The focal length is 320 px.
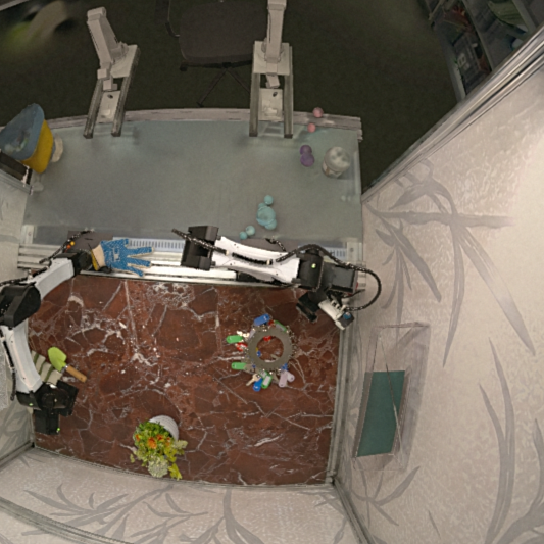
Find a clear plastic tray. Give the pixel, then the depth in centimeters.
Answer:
[394,343], 68.9 centimeters

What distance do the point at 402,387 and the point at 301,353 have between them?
1.265ft

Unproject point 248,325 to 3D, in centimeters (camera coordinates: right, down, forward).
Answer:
(-7.2, 16.5, 99.2)

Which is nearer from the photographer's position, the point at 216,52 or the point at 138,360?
the point at 138,360

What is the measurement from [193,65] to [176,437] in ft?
6.610

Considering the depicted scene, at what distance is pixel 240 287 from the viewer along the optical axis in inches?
39.24

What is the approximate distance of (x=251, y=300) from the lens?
0.997 m

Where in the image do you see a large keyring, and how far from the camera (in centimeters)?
[254, 356], 97.1 centimeters

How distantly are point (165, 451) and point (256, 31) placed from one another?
1882 millimetres

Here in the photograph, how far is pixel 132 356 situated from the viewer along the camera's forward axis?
37.65 inches

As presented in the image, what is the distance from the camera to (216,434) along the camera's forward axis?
3.163ft

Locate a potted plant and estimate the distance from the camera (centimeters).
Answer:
(154, 444), 75.8 centimeters

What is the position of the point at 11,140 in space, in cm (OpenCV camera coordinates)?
(-98.1, -48.0, 86.1)

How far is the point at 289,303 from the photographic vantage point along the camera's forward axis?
100.6 centimetres

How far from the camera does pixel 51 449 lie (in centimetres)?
90.3

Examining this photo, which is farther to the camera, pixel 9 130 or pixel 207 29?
pixel 207 29

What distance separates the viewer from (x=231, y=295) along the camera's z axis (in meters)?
0.993

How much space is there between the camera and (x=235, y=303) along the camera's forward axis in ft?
3.257

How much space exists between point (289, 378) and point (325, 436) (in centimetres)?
25.4
